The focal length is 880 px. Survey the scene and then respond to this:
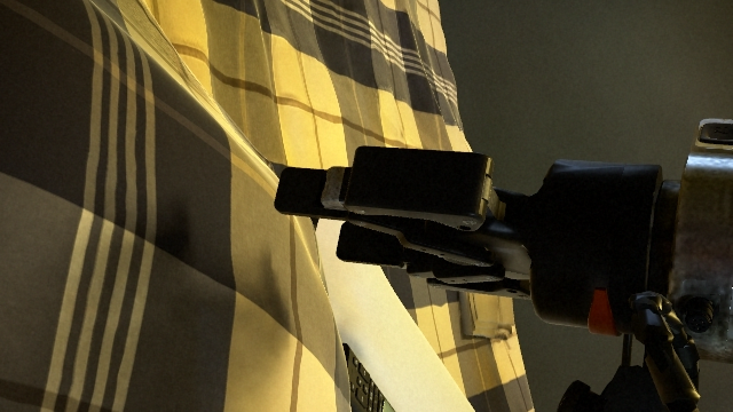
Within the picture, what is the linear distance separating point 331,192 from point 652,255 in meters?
0.14

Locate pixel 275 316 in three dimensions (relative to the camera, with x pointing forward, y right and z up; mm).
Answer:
(464, -48, -58)

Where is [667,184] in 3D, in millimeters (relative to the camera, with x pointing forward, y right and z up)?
(369, 126, 9)

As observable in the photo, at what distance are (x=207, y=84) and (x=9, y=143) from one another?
474 millimetres

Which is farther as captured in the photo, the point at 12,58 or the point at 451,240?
the point at 451,240

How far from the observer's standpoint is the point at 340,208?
1.274 feet

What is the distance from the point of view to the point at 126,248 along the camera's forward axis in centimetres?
36.7

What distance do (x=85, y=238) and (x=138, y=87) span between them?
8.8 cm

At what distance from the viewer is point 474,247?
389 millimetres

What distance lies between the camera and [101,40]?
0.39 meters

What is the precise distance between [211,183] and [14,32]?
125 mm

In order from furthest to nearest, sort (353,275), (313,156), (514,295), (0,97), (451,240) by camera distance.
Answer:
(313,156) > (353,275) > (514,295) > (451,240) > (0,97)

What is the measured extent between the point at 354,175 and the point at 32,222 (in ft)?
0.41

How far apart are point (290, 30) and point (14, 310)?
74.8 cm

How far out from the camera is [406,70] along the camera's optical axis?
1.39 metres

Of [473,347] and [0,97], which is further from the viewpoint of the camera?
[473,347]

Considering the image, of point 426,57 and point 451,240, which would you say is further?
point 426,57

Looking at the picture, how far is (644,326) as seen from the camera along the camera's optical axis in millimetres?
280

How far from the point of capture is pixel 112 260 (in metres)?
0.36

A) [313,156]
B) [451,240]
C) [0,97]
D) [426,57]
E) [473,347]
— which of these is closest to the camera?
[0,97]

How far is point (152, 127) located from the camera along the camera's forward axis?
40.6 centimetres

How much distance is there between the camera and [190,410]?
386mm

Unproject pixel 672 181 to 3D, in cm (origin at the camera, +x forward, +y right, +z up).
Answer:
(37.3, 13.0, 1.0)
